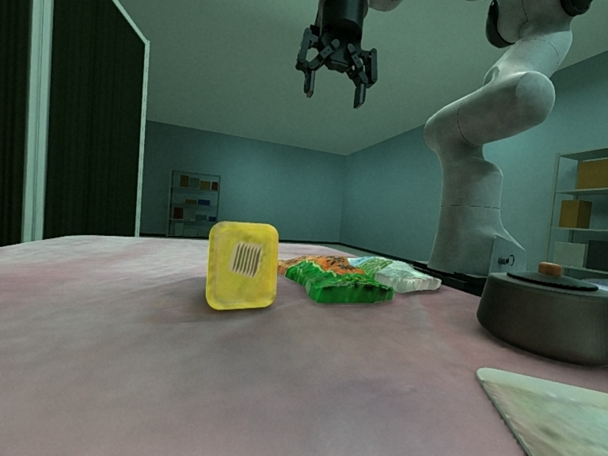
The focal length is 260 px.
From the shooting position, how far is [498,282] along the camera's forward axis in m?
0.235

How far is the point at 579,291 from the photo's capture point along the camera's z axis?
20.4cm

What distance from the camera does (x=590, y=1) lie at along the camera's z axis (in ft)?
1.708

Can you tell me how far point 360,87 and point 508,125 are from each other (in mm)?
280

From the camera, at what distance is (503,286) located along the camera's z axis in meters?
0.229

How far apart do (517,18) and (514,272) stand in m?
0.697

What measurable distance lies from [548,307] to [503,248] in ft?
1.238

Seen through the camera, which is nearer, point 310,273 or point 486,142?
point 310,273

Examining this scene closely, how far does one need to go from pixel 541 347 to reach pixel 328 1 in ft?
1.798

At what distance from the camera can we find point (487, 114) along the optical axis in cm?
48.4

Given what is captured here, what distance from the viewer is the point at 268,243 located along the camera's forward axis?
0.876 ft

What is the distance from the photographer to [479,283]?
47.5 cm

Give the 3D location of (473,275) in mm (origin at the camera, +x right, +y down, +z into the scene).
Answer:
(329, 91, 499)

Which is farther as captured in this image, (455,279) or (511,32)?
(511,32)

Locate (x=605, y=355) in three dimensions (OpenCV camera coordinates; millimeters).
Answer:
(218, 92, 187)

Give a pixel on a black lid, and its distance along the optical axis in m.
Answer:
(546, 274), 0.228 m

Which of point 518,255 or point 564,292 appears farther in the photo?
point 518,255

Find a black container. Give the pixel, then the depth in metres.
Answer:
(543, 328), 0.200 metres

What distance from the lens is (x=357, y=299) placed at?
0.303 meters
